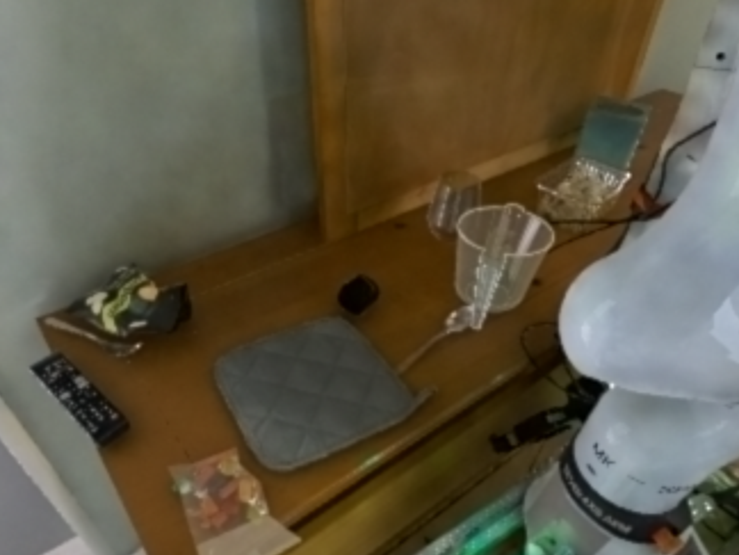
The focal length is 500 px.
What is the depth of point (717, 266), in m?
0.33
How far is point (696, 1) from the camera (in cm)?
135.4
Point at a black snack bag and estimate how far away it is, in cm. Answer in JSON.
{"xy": [140, 304], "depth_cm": 67.5}
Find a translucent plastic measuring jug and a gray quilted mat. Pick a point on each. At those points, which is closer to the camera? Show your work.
Translucent plastic measuring jug: pixel (484, 261), depth ≈ 68.6 cm
Gray quilted mat: pixel (286, 414), depth ≈ 62.0 cm
Comparison: 62.0 < 68.6
Answer: gray quilted mat
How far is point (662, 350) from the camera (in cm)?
35.4
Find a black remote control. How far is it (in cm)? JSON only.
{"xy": [83, 400], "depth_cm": 60.7}
